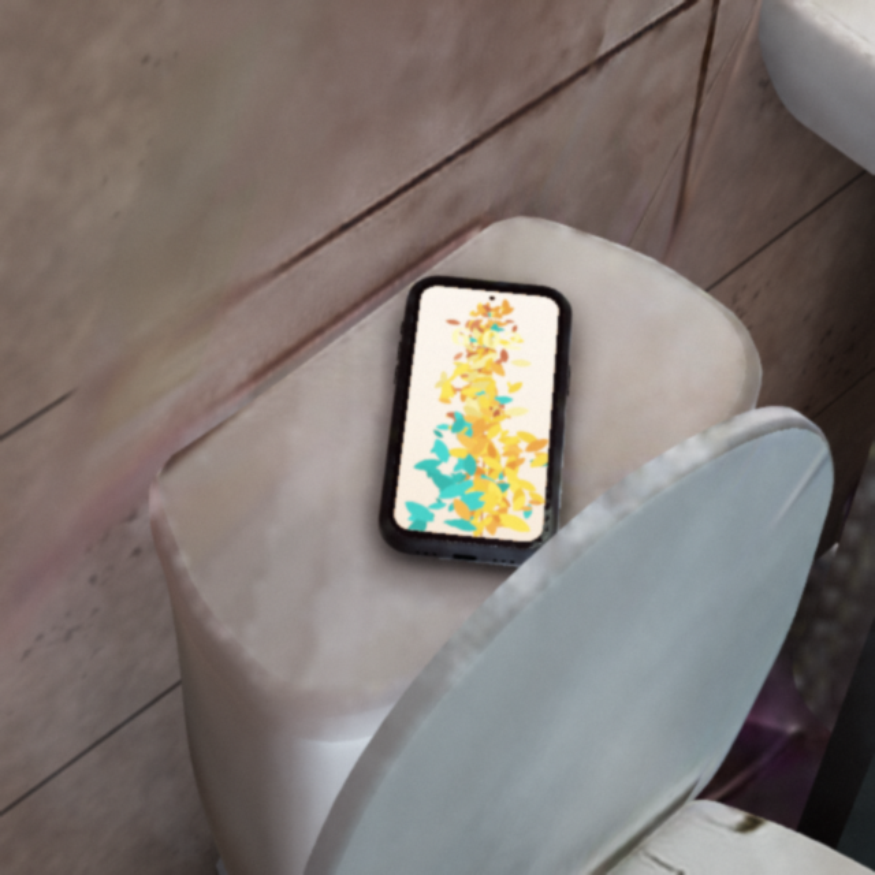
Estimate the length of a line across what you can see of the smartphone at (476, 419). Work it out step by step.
True size ≈ 8.4 cm
Endpoints: (391, 411), (564, 429)
Size in the image = sqrt((564 - 391)^2 + (429 - 411)^2) = 174 px
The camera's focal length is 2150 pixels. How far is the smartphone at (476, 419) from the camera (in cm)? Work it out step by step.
Distance = focal length * true size / size in the image = 2150 * 8.4 / 174 = 103.8 cm
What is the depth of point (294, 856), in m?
1.120
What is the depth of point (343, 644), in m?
0.973
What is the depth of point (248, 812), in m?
1.127
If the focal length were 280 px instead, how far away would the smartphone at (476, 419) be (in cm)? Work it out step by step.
Distance = focal length * true size / size in the image = 280 * 8.4 / 174 = 13.5 cm
